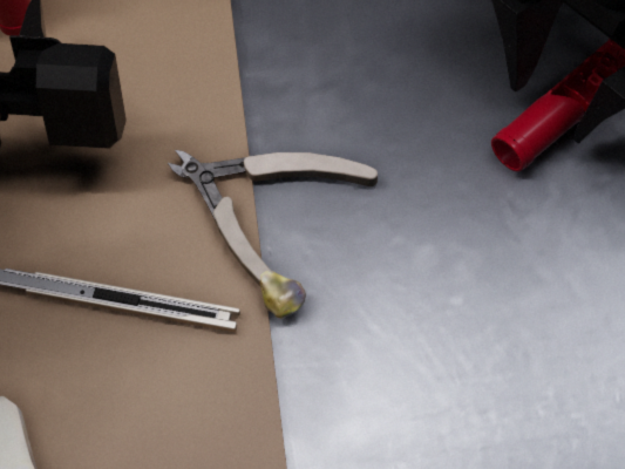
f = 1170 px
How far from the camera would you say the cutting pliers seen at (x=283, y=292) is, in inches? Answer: Looks like 25.9 inches.
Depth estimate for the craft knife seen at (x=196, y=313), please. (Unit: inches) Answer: Estimated at 26.2 inches.
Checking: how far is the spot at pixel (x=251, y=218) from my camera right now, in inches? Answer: 27.4 inches from the camera.
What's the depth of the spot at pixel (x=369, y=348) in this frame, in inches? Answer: I'd say 26.0 inches.
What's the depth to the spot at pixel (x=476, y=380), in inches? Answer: Around 25.6 inches.
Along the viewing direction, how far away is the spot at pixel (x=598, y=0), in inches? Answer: I'd estimate 24.0 inches.
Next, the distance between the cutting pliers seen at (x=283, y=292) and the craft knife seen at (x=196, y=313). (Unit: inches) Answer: It's about 2.0 inches.
